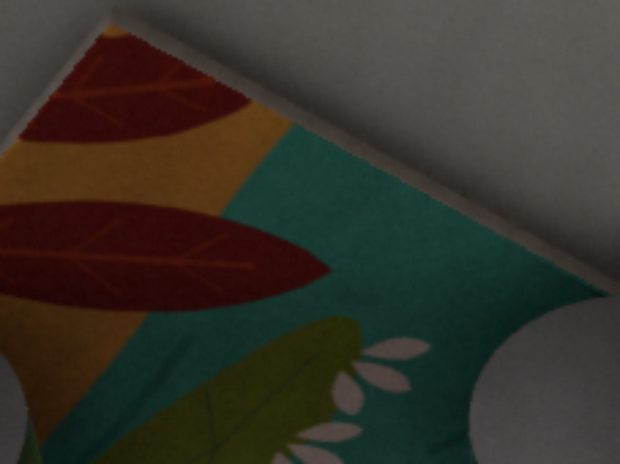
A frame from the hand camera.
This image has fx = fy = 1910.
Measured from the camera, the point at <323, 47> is 117mm away.
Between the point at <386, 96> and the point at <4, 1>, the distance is 24mm.
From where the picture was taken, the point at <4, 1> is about 115mm away.
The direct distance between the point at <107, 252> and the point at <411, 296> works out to 20mm.
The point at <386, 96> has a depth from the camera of 119mm.
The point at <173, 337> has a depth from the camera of 131mm.
